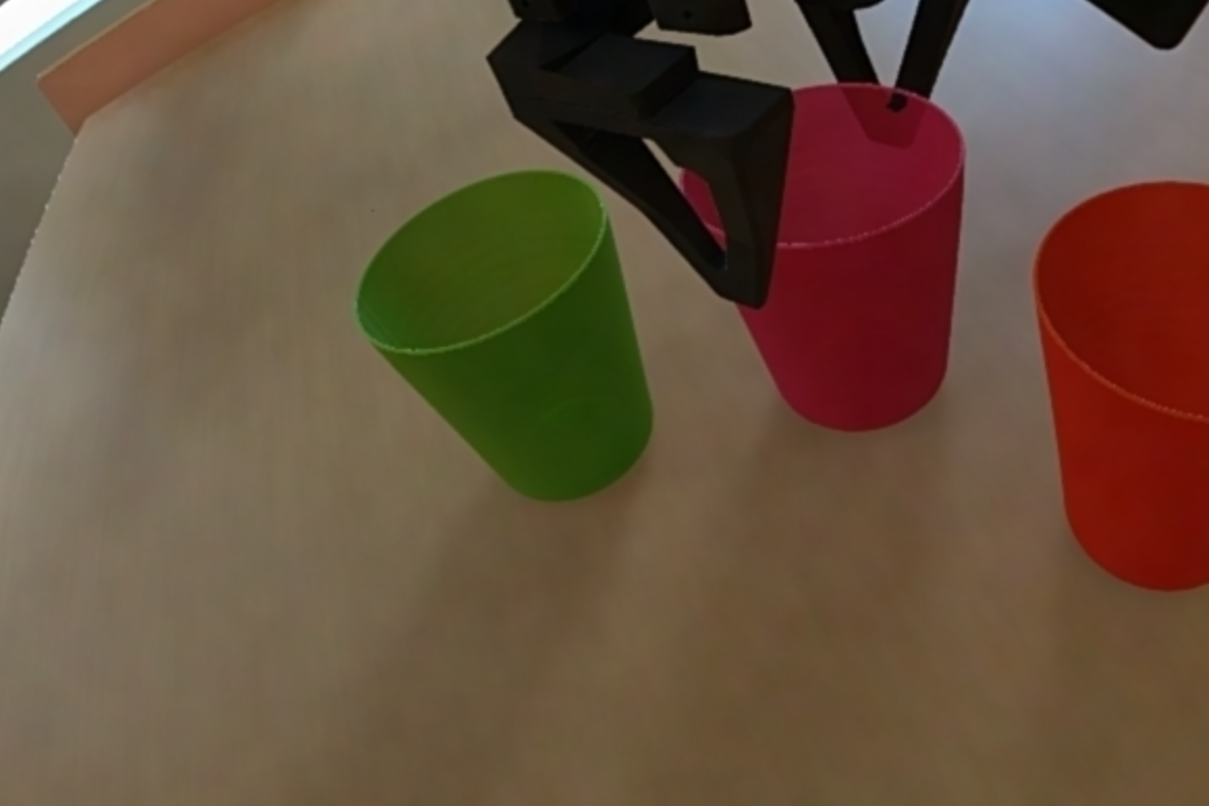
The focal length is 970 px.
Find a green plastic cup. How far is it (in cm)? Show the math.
Position in the image: (503, 275)
Opposite edges: (426, 206), (649, 439)
Size in pixels = √((649 − 426)² + (439 − 206)²) = 323 px
True size ≈ 10.2 cm
Depth = focal length × true size ÷ size in pixels = 970 × 10.2 ÷ 323 = 30.6 cm
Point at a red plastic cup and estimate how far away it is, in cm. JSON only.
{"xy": [1149, 287], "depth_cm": 21.9}
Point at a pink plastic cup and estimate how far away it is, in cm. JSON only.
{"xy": [881, 210], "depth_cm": 28.2}
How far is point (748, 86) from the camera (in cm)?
17.3
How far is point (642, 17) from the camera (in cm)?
19.5
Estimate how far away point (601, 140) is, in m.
0.209
